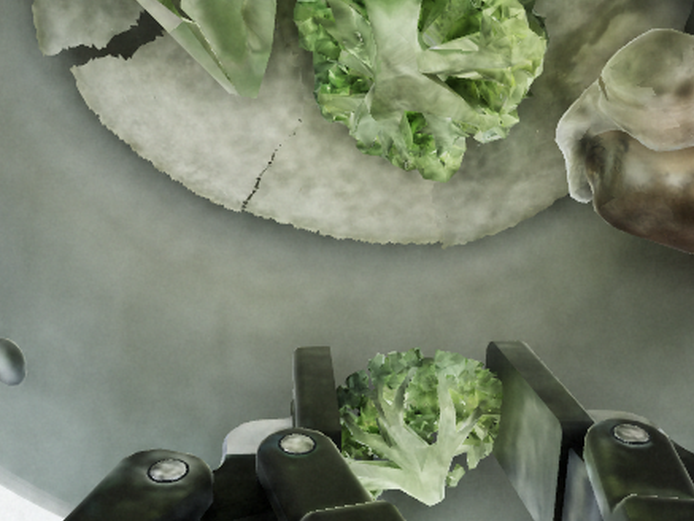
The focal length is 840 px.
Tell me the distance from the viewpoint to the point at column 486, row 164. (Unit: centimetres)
22.9 cm
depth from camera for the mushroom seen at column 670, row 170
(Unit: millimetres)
184 mm
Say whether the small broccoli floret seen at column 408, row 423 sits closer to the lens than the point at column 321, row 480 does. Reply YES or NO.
NO
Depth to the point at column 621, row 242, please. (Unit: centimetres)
22.5 cm
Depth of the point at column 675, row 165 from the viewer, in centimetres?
18.4 cm
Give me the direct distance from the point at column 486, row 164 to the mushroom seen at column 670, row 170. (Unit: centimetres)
5.5 cm
